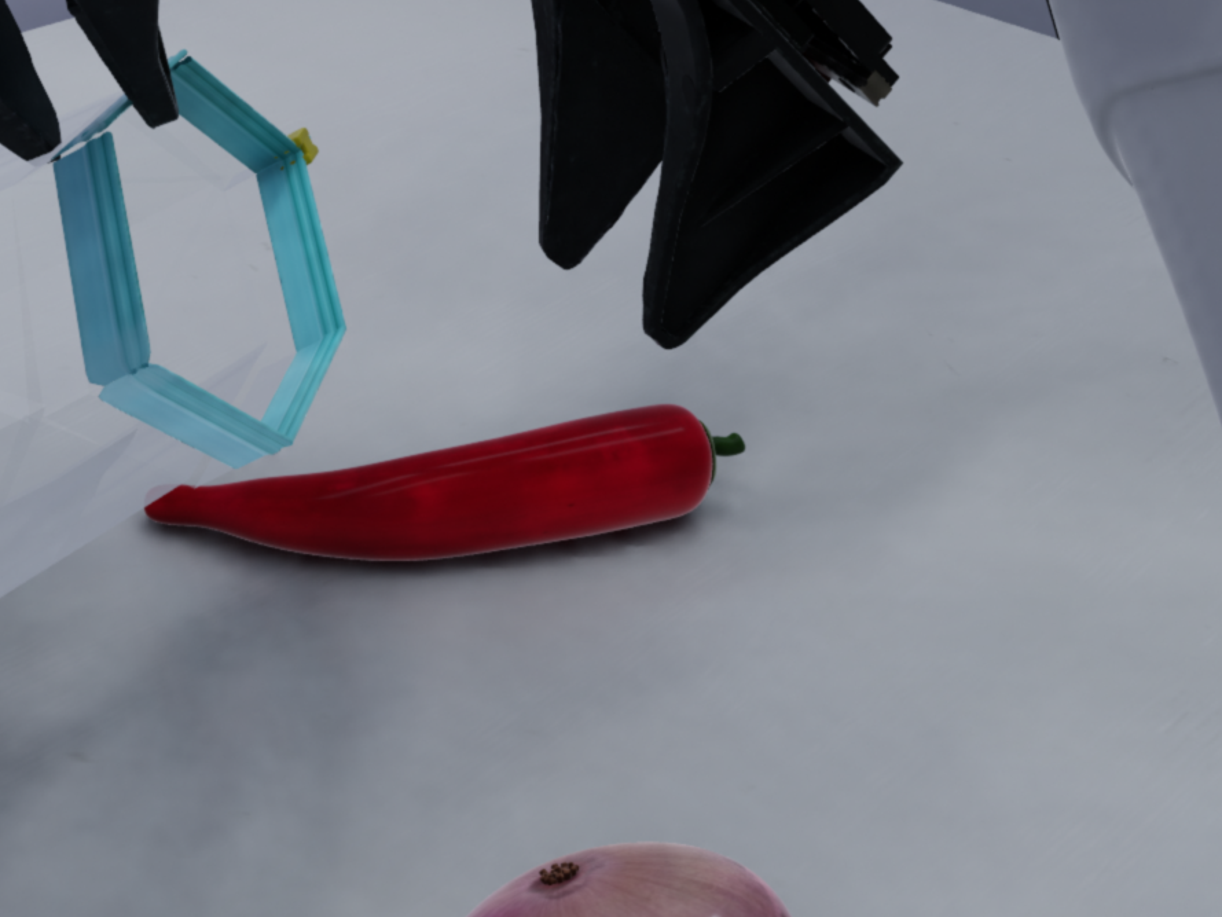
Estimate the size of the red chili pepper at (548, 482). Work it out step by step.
Real size ≈ 15.6 cm
Endpoints: (232, 536), (745, 449)
Size in pixels = √((745 - 232)² + (536 - 449)²) = 520 px
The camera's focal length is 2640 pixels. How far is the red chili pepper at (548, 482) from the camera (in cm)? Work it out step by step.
Distance from the camera = focal length · real size / size in pixels = 2640 · 15.6 / 520 = 79.2 cm
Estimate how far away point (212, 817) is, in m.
0.630
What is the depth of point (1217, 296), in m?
0.263
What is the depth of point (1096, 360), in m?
0.918
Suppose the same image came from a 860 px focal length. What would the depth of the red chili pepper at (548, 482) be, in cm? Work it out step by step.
Distance from the camera = focal length · real size / size in pixels = 860 · 15.6 / 520 = 25.8 cm
